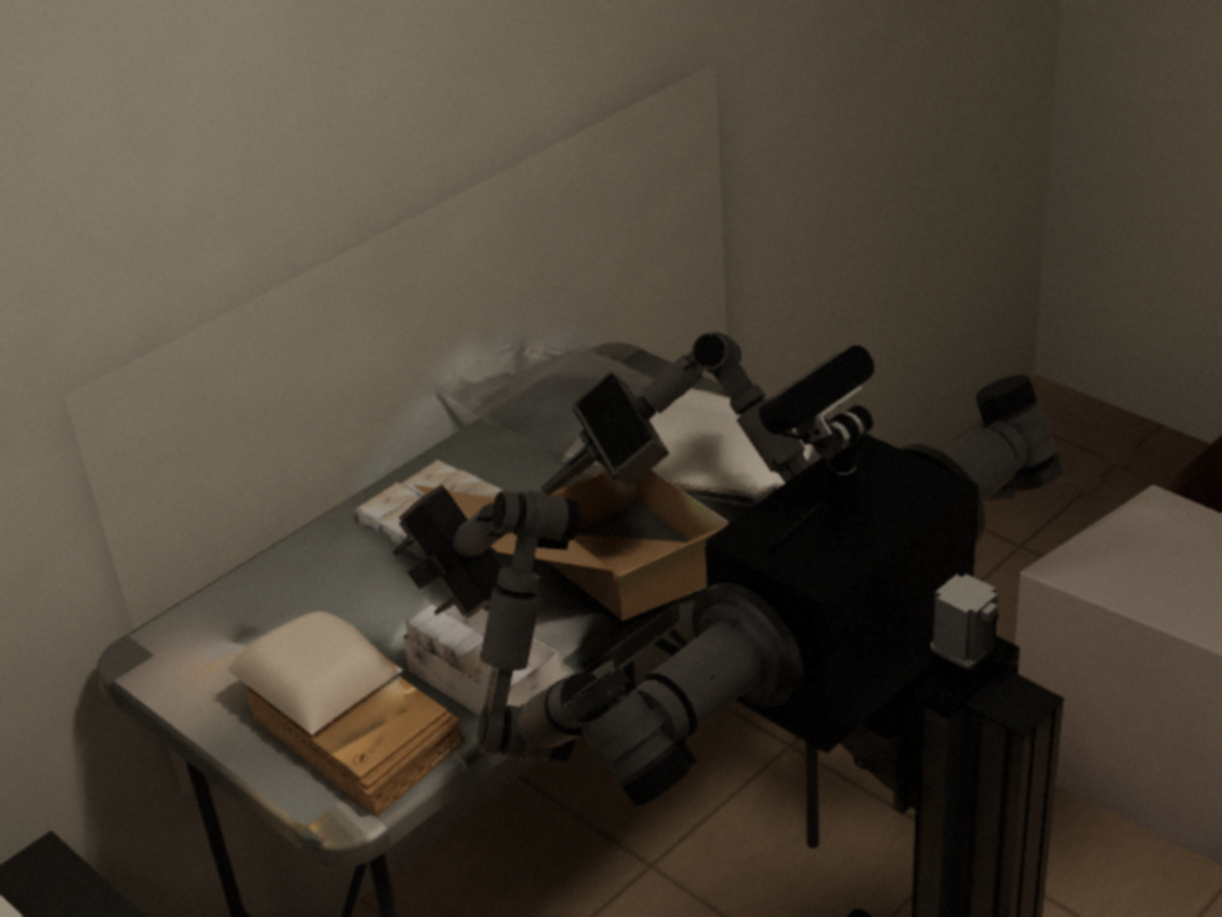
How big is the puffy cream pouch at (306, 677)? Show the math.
Actual span ≈ 15.7 cm
Edges: (280, 709), (351, 625)
Span in the image = √((351 − 280)² + (709 − 625)²) = 110 px
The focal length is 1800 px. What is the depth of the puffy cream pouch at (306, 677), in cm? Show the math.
Distance = focal length × actual span / span in the image = 1800 × 15.7 / 110 = 256.9 cm
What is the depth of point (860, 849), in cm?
346.7
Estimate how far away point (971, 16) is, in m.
3.903
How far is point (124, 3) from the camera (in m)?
2.389
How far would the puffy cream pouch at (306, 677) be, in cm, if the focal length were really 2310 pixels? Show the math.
Distance = focal length × actual span / span in the image = 2310 × 15.7 / 110 = 329.7 cm
